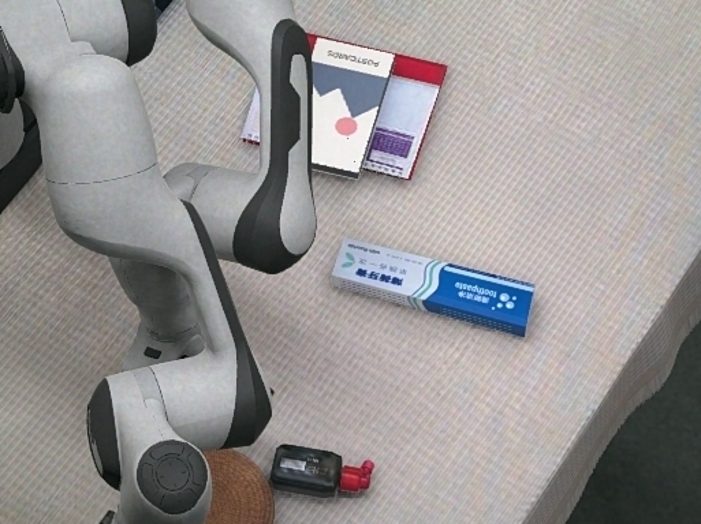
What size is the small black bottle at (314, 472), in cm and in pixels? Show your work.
Actual size ~ 7.7 cm
Edges: (271, 465), (341, 477)
Size in the image = sqrt((341 - 271)**2 + (477 - 465)**2) = 71 px
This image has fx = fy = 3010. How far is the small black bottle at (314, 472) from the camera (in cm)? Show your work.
Depth = focal length * actual size / size in the image = 3010 * 7.7 / 71 = 326.4 cm
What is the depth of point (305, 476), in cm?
327.1
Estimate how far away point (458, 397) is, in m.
3.366
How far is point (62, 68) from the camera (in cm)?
288.1
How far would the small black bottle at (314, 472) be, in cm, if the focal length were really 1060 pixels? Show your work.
Depth = focal length * actual size / size in the image = 1060 * 7.7 / 71 = 115.0 cm
